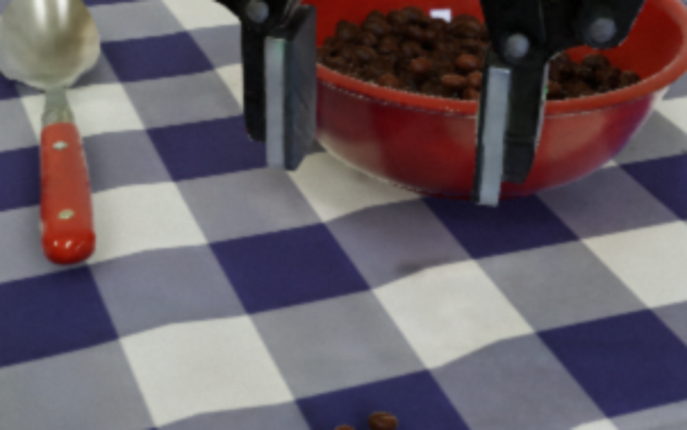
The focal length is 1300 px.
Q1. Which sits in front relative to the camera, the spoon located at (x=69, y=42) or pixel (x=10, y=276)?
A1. pixel (x=10, y=276)

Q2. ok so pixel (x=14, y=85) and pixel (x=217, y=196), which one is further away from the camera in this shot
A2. pixel (x=14, y=85)

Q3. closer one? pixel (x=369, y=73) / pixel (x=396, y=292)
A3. pixel (x=396, y=292)

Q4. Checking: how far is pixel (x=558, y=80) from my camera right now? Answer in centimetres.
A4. 51.5 centimetres

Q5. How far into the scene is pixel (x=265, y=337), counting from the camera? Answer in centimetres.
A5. 39.1 centimetres

